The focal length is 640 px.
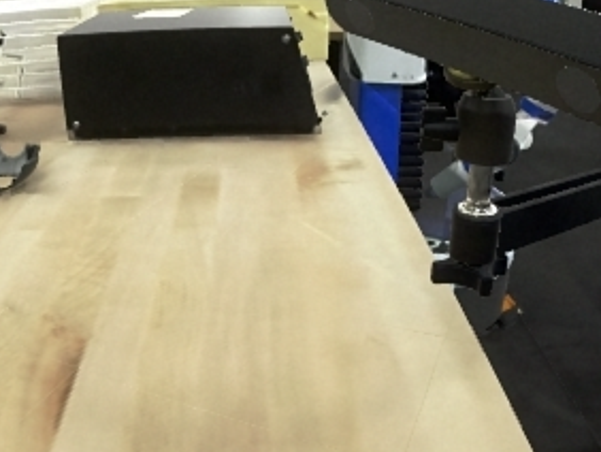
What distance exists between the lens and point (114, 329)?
1.472ft

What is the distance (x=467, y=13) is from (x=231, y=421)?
0.855ft

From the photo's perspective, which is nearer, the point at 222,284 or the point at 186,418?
the point at 186,418

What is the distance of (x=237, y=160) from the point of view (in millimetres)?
768

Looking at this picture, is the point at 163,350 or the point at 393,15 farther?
the point at 163,350

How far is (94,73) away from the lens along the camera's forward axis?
789 mm

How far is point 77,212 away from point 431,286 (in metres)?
0.360

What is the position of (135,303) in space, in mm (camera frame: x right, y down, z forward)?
(-127, 61, 481)

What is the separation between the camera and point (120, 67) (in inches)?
31.05

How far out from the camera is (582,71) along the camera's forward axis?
0.207m

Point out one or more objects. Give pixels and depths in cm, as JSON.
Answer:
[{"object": "black equipment case", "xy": [218, 84], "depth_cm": 81.0}]

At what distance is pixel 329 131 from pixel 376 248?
0.347 metres

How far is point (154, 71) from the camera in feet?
2.610

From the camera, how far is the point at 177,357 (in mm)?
423

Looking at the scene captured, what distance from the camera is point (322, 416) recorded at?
0.374m

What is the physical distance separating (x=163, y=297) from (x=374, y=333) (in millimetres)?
165

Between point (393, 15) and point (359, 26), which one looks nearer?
point (393, 15)

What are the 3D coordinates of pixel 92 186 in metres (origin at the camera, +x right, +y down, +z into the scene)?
(-0.233, -0.043, 0.691)
